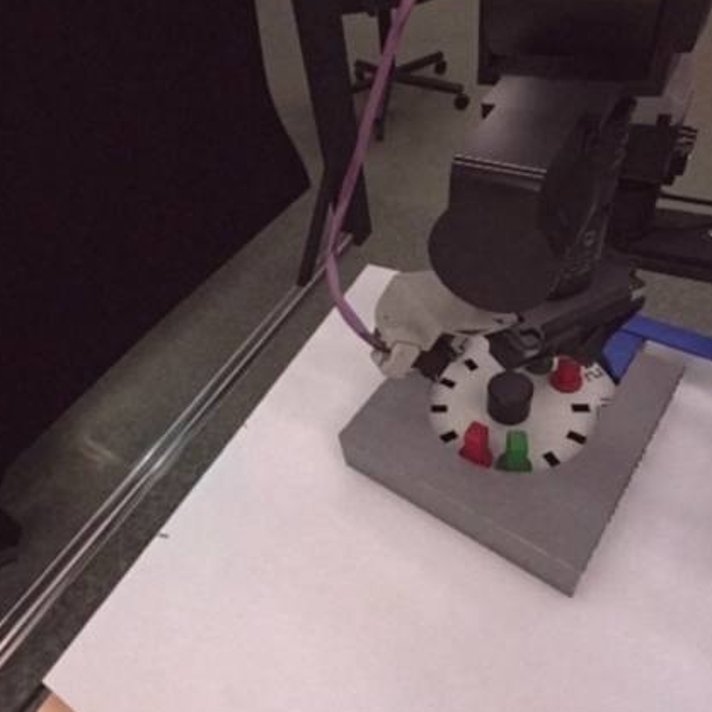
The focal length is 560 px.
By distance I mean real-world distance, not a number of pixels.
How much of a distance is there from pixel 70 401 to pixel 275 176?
2.810 ft

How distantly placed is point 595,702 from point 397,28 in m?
0.389

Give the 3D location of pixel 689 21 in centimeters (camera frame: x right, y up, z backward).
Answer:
(12.5, 12.6, -21.9)

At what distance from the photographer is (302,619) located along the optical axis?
1.308 ft

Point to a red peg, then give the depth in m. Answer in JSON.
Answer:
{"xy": [479, 450], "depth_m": 0.402}

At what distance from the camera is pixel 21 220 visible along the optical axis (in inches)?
42.14

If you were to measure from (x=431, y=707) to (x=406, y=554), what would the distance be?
101 millimetres

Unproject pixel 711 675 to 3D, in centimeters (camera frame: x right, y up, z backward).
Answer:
(21.6, -19.5, -34.8)

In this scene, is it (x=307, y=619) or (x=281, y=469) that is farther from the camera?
(x=281, y=469)

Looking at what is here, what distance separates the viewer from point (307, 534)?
0.442 metres

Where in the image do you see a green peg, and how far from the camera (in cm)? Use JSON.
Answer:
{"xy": [520, 445], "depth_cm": 38.6}

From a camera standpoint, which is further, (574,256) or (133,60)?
(133,60)

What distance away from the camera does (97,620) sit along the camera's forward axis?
16.39 inches

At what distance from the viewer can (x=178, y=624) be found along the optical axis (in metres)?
0.407

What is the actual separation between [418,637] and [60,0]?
1.158 m

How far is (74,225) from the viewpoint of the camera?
1163 millimetres

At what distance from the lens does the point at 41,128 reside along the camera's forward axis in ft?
3.380

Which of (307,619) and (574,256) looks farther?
(307,619)

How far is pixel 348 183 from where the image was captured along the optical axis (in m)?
0.304
